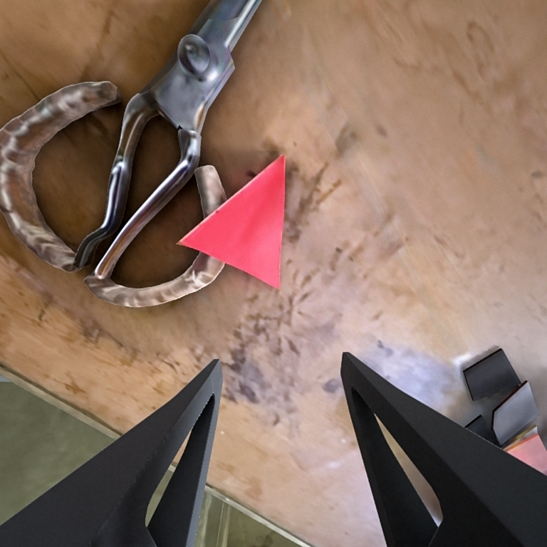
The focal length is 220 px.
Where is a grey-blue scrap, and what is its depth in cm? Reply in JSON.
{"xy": [513, 410], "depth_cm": 18.0}
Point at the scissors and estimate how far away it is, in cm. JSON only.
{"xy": [183, 109], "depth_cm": 11.2}
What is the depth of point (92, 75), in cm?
11.5
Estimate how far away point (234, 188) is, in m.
0.13
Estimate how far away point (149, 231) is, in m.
0.14
